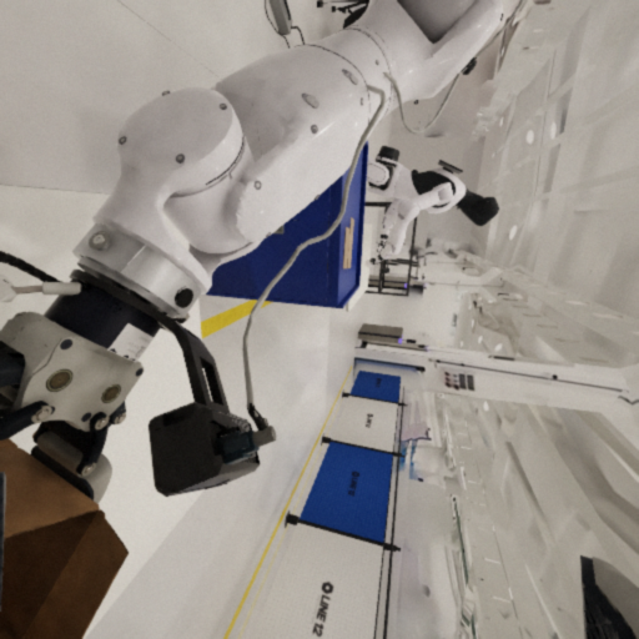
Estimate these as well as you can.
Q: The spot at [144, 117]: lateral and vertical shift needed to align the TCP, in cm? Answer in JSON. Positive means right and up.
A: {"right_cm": -10.2, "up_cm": 18.9}
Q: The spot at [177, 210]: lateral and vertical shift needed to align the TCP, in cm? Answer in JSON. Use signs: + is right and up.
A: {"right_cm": -8.7, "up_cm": 13.7}
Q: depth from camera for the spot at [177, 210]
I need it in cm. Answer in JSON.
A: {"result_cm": 21.3}
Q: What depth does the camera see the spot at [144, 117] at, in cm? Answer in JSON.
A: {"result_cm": 20.1}
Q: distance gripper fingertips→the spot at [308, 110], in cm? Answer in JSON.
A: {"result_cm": 24.8}
